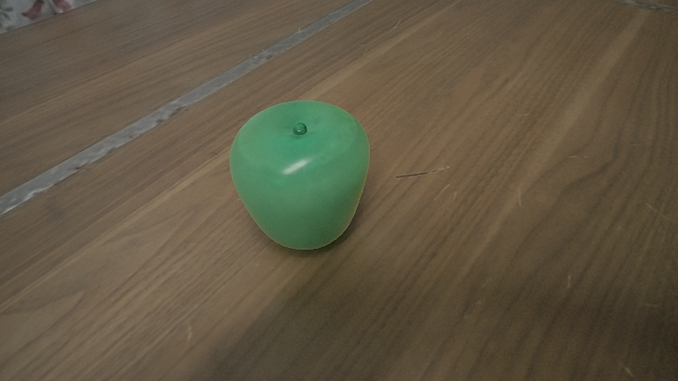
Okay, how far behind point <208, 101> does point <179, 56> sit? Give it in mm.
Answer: Depth difference is 55 millimetres.
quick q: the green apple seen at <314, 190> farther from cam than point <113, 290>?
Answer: No
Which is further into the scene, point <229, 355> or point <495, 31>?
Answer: Point <495, 31> lies farther out.
